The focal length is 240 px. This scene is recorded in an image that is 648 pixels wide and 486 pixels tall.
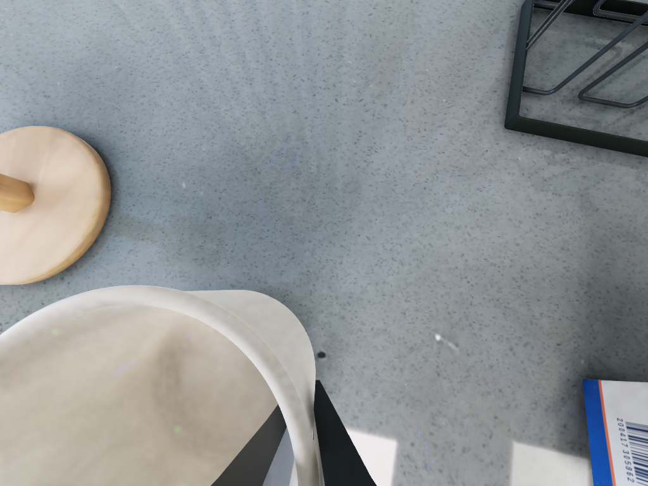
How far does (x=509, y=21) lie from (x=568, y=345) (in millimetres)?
270

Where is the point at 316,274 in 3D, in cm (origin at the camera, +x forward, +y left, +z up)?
(17.8, 0.5, -2.4)

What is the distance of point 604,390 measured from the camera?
0.487ft

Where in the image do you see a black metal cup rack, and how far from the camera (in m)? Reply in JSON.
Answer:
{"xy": [602, 140], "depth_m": 0.180}

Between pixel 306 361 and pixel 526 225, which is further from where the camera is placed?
pixel 526 225

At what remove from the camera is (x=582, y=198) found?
182 millimetres

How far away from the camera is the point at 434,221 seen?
0.182m

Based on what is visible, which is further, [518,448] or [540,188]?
[540,188]

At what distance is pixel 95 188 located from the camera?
0.184 meters

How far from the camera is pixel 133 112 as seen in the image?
0.205m

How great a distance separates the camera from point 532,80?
0.655 ft

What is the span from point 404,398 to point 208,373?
12.9 centimetres

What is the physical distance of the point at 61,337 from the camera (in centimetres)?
6.9

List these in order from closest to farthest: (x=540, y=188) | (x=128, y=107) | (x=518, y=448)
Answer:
(x=518, y=448)
(x=540, y=188)
(x=128, y=107)

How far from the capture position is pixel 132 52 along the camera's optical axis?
21.5cm

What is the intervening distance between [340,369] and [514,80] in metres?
0.265

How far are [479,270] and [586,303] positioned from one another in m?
0.076

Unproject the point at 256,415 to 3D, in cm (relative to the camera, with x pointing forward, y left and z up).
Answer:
(13.1, 3.7, -9.5)
